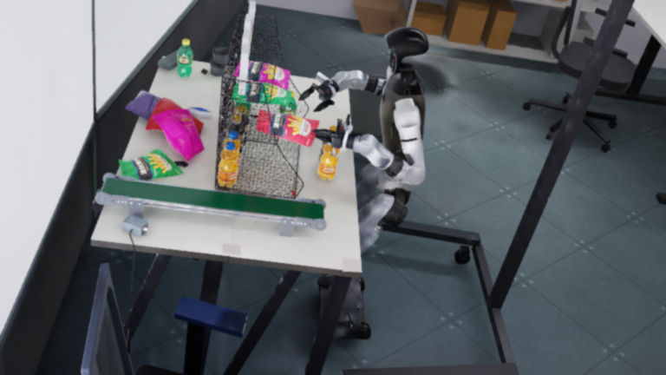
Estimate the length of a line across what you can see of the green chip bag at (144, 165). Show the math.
Actual size: about 17.8 cm
Opposite edges: (121, 169), (173, 161)
Size in the image = sqrt((173 - 121)^2 + (169 - 161)^2) = 53 px
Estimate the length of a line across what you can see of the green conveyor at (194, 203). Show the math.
Actual size: about 68.6 cm
Opposite edges: (97, 192), (325, 220)
Size in the image = sqrt((325 - 97)^2 + (220 - 192)^2) = 230 px
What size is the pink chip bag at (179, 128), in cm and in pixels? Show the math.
Actual size: about 18.2 cm
Opposite edges: (168, 110), (196, 154)
Size in the image = sqrt((196 - 168)^2 + (154 - 110)^2) = 52 px
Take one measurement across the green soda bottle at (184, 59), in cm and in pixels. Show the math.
Actual size: about 12.6 cm
Opposite edges: (183, 76), (185, 45)
Size in the image = sqrt((185 - 183)^2 + (76 - 45)^2) = 31 px
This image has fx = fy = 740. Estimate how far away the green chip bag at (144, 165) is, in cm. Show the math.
Distance = focal length * actual size / size in the image = 740 * 17.8 / 53 = 248.5 cm
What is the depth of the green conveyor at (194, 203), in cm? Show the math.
Distance = focal length * actual size / size in the image = 740 * 68.6 / 230 = 220.7 cm
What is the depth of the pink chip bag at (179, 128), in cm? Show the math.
Distance = focal length * actual size / size in the image = 740 * 18.2 / 52 = 259.0 cm
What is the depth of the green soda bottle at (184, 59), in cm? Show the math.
Distance = focal length * actual size / size in the image = 740 * 12.6 / 31 = 300.8 cm
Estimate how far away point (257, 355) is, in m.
2.891
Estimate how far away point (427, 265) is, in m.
3.510
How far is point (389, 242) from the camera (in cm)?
359.7
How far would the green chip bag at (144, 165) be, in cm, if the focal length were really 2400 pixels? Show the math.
Distance = focal length * actual size / size in the image = 2400 * 17.8 / 53 = 806.0 cm
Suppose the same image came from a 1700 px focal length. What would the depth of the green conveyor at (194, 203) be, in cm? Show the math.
Distance = focal length * actual size / size in the image = 1700 * 68.6 / 230 = 507.0 cm
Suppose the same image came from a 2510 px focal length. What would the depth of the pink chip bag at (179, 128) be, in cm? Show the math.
Distance = focal length * actual size / size in the image = 2510 * 18.2 / 52 = 878.5 cm
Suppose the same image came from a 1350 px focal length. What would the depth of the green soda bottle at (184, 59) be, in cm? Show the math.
Distance = focal length * actual size / size in the image = 1350 * 12.6 / 31 = 548.7 cm
